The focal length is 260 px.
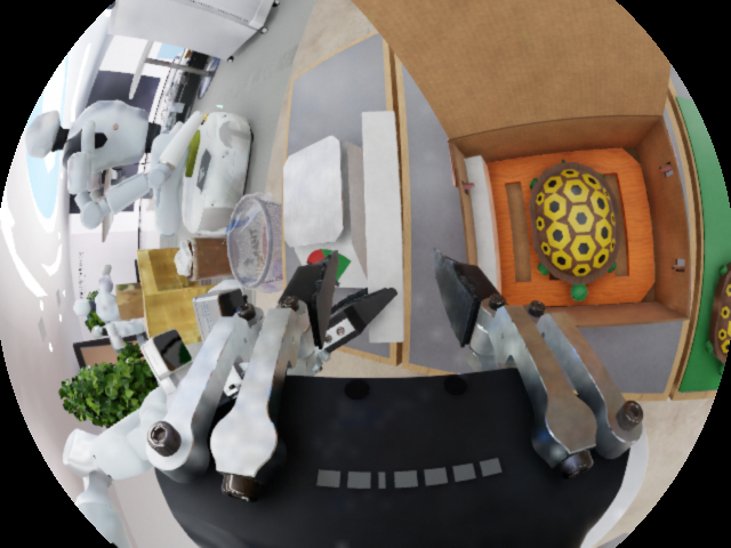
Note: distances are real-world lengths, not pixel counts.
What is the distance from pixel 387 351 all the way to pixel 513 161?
32.1 centimetres

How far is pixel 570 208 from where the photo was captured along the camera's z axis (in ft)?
0.585

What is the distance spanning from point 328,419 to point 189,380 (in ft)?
0.090

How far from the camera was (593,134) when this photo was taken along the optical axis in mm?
156

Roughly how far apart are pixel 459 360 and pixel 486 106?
300mm

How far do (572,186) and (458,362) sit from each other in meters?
0.258

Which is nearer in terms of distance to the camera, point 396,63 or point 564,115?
point 564,115

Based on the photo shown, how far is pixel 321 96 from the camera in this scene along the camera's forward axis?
0.429 m

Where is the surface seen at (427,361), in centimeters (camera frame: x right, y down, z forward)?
(9.0, 12.6, 34.7)

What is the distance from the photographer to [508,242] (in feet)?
0.856

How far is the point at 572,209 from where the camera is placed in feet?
0.580

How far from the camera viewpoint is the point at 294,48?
2.755 feet

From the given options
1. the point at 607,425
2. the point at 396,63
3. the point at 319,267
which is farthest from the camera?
the point at 396,63

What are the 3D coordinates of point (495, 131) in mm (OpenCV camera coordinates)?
(121, -133, 192)

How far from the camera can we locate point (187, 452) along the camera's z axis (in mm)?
25

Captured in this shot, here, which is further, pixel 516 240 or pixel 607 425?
pixel 516 240

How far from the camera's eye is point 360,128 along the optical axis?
0.381 m
